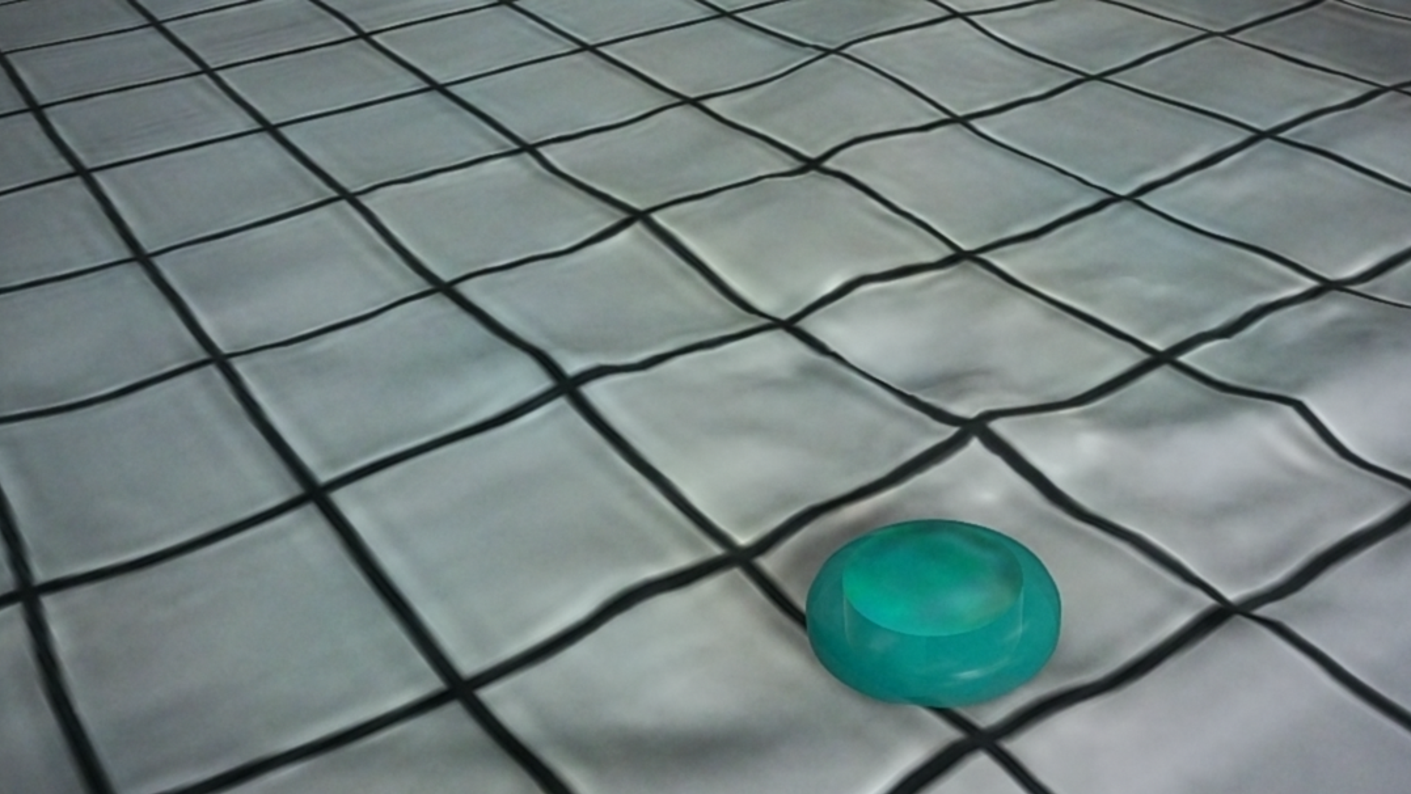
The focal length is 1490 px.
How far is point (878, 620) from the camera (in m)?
0.162
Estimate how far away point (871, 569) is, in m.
0.169
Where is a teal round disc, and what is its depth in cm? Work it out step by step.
Position in the image: (971, 582)
Opposite edges: (806, 613), (1060, 613)
Span in the image = 1060 − 806 = 254 px
Physical span ≈ 2.8 cm
Depth = focal length × physical span / span in the image = 1490 × 2.8 / 254 = 16.4 cm
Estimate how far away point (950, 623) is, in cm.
16.1
